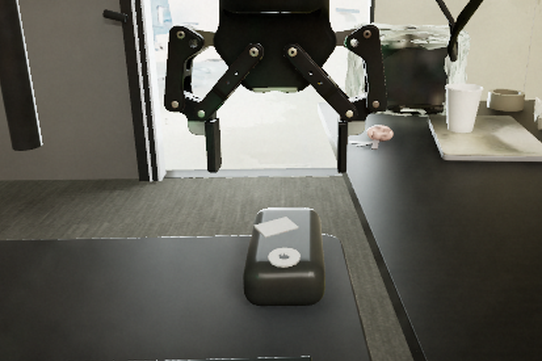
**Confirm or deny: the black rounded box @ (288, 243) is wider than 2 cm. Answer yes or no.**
Yes

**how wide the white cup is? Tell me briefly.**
About 6.7 cm.

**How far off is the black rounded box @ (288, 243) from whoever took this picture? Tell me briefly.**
Estimated at 33.7 cm.

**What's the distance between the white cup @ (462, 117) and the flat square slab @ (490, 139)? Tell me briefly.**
roughly 7.8 cm

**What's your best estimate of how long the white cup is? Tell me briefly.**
I'd guess 12.3 cm.

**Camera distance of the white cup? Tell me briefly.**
It's roughly 106.2 cm from the lens.

